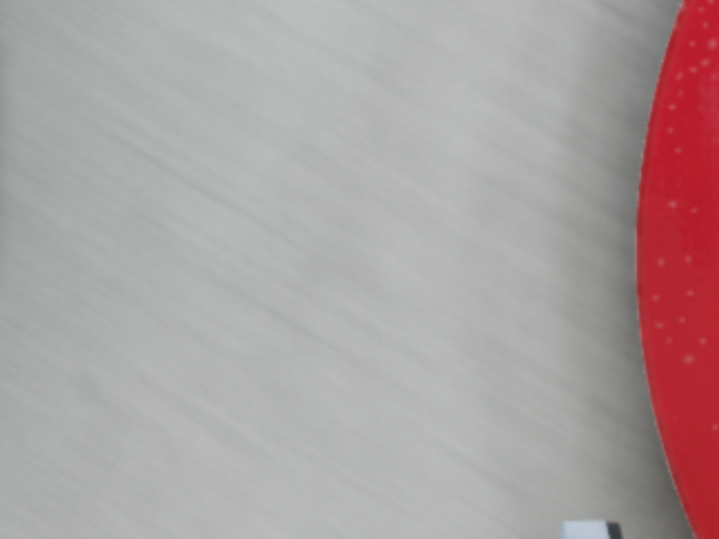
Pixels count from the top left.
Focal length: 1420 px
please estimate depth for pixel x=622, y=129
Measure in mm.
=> Around 269 millimeters
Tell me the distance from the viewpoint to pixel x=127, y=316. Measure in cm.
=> Around 32.4 centimeters
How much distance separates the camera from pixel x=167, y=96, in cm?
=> Around 30.6 centimeters
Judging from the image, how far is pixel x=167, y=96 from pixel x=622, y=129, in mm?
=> Around 99 millimeters
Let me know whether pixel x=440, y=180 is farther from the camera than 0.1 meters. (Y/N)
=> Y
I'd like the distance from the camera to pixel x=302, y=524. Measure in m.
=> Around 0.321 meters
